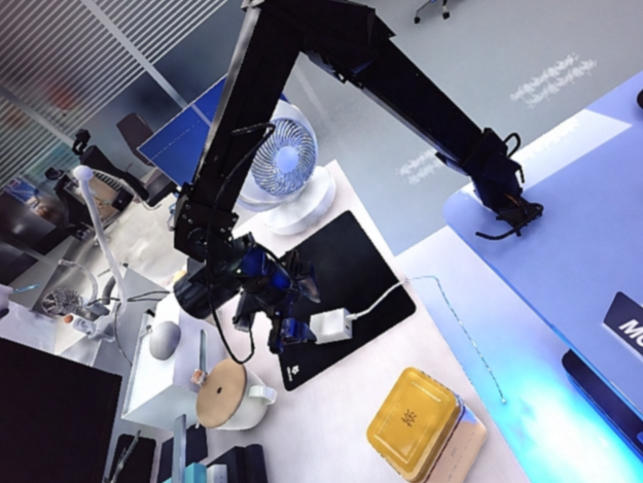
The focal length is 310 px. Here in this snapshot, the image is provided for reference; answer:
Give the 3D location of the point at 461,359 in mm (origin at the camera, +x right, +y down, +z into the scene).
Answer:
(492, 417, 1115)

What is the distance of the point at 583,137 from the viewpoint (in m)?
0.519

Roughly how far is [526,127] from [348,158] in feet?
3.617

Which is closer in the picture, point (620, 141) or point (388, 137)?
point (620, 141)

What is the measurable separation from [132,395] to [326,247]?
0.451 meters

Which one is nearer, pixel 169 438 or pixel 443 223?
pixel 169 438

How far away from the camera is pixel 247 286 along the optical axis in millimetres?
401

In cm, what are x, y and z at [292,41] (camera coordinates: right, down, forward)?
(-2.6, -17.9, 28.2)

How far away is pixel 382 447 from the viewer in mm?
285

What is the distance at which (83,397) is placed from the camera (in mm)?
422

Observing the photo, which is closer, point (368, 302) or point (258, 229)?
point (368, 302)

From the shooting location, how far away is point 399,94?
13.47 inches

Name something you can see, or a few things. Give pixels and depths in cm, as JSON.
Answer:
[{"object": "black box", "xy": [256, 457], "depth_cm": 46.3}, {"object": "white mug", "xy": [253, 402], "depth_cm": 49.4}, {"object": "wooden mug lid", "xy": [229, 377], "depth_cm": 50.5}, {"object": "yellow tin box", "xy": [462, 455], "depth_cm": 31.7}, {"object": "white charger", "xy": [333, 322], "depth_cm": 51.7}]

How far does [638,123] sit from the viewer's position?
0.484 m

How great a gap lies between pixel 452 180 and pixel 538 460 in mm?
1199

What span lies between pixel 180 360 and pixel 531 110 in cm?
193.6

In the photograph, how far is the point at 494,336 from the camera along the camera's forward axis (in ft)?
3.624

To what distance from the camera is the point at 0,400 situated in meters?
0.347
